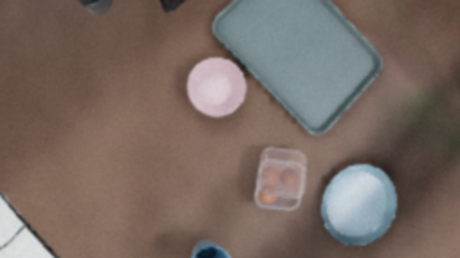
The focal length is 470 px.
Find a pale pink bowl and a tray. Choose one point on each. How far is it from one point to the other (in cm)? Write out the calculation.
Pale pink bowl: pixel (213, 82), depth ≈ 98.4 cm
Tray: pixel (285, 51), depth ≈ 102.2 cm
Gap in the image plane ≈ 16.9 cm
Depth gap = 102.2 − 98.4 = 3.8 cm
Distance = √(gap in the image plane² + depth gap²) = √(16.9² + 3.8²) = 17.3 cm
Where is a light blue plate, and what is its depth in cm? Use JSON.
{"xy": [358, 222], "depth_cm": 102.7}
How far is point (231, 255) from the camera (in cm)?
97.4
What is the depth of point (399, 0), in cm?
109.4
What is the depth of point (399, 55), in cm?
108.4
